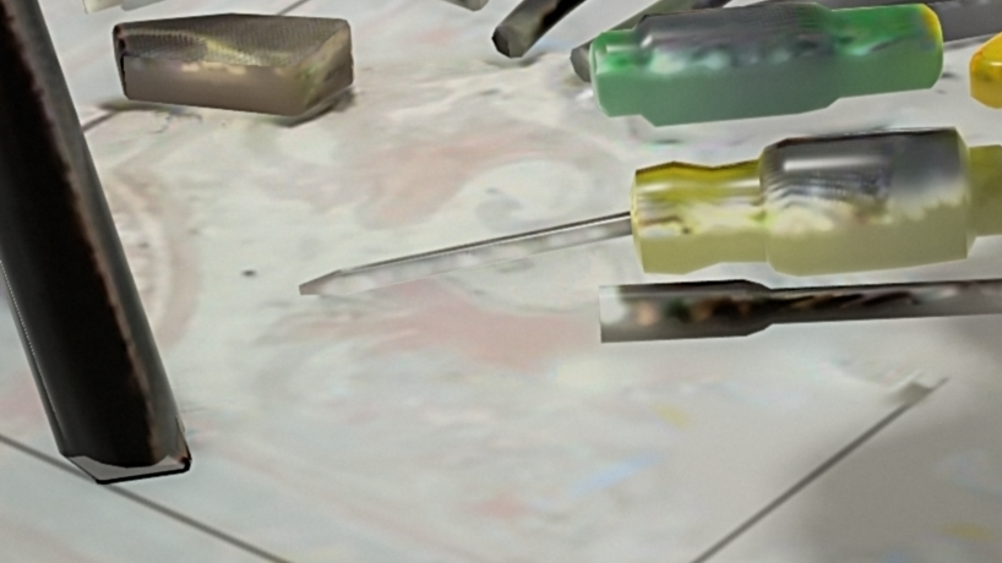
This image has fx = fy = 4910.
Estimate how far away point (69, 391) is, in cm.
128.0
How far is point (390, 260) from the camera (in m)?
1.36
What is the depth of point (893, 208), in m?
1.34
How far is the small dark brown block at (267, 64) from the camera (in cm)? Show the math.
Physical size ≈ 7.2 cm
Edges: (114, 56), (353, 69)
Size in pixels = √((353 − 114)² + (69 − 56)²) = 239 px
Depth = focal length × physical size ÷ size in pixels = 4910 × 7.2 ÷ 239 = 147.9 cm
